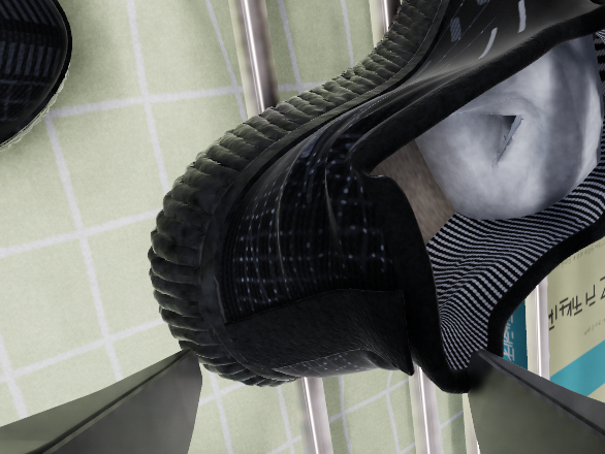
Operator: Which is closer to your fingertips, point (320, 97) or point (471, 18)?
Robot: point (320, 97)
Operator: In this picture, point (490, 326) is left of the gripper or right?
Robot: right
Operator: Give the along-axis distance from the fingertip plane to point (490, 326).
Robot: 2.1 cm
